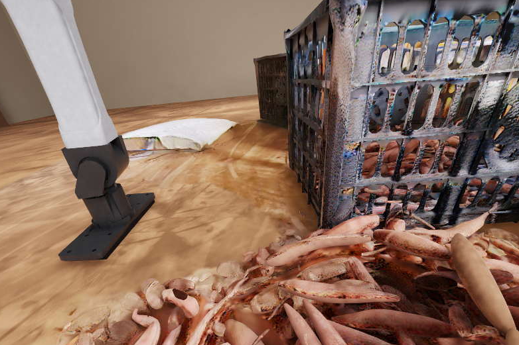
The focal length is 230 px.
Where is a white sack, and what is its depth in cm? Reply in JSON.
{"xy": [195, 136], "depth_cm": 81.6}
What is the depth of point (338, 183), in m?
0.288
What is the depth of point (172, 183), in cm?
59.4
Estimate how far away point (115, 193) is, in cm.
38.9
